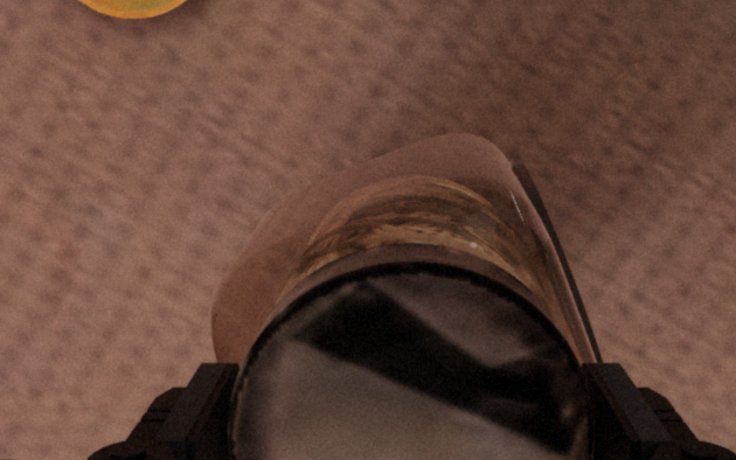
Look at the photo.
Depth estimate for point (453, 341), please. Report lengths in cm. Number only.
14.8
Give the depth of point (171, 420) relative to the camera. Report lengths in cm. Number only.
13.8
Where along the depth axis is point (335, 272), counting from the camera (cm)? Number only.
15.2
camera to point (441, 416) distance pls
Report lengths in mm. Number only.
151
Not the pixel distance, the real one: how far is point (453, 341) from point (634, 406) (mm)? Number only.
33
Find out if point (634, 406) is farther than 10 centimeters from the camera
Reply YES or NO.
YES.
